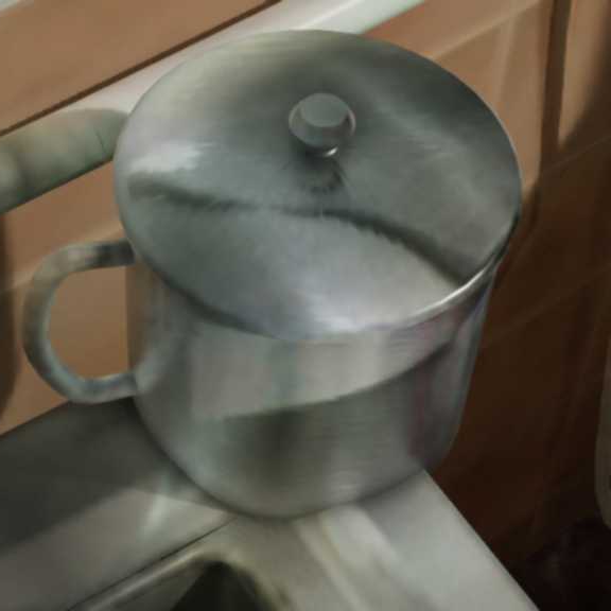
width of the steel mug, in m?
Close to 0.132 meters.
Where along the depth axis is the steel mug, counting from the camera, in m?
About 0.505 meters.
